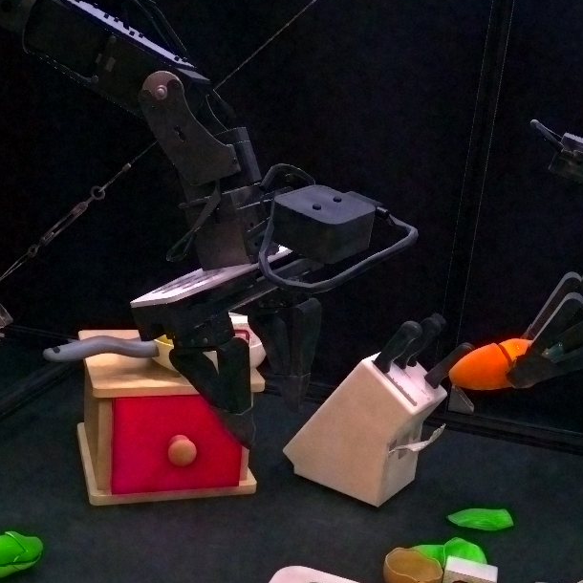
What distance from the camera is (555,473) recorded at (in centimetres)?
85.7

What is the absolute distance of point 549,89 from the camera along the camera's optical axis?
33.56 inches

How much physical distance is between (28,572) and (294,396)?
0.789 feet

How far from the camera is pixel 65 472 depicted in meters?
0.758

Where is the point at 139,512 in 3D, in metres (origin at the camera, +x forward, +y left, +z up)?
(0.704, 0.130, -0.189)

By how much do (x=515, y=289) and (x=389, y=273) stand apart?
0.138 meters

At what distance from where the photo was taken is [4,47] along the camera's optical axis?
100.0cm

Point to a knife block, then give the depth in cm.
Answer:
(330, 445), 75.9 cm

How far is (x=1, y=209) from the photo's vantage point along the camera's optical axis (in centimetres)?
105.2

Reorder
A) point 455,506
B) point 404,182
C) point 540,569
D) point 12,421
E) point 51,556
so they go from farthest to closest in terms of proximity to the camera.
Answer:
1. point 404,182
2. point 12,421
3. point 455,506
4. point 540,569
5. point 51,556

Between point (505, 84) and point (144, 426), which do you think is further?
point (505, 84)

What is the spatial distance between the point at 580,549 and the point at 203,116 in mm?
487

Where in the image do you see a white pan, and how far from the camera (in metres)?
(100, 341), 0.686 metres

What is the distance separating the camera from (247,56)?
925 millimetres

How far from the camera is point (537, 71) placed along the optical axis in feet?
2.793

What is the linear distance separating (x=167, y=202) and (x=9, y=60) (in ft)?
0.848

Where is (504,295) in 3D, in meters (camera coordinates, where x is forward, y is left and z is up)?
(0.912, -0.231, -0.005)

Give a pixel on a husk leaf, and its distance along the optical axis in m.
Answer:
(474, 521), 0.733 m

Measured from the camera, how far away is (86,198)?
1.017 metres
